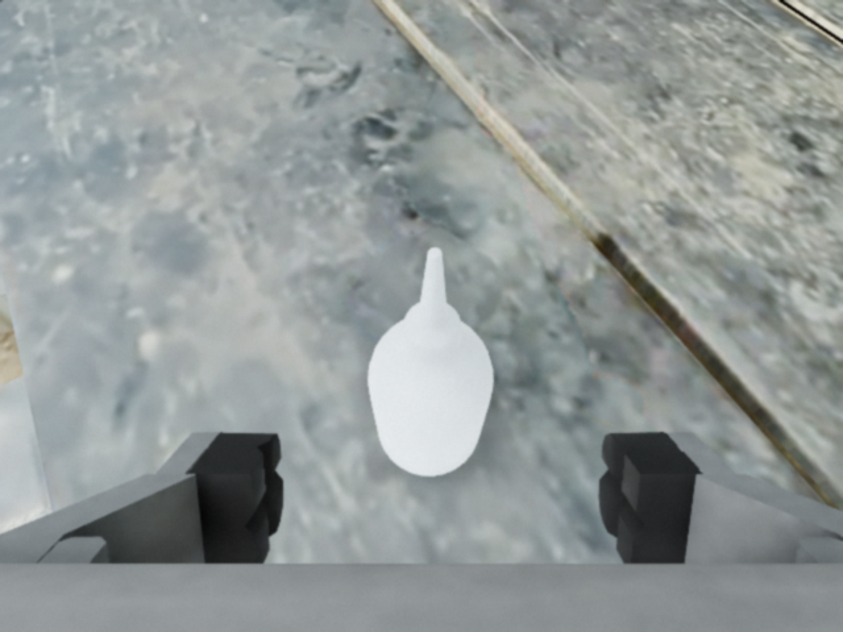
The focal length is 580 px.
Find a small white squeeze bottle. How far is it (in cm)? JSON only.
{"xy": [422, 436], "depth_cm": 13.3}
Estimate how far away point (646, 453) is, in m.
0.09
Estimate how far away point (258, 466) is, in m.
0.09
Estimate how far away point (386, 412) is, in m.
0.13
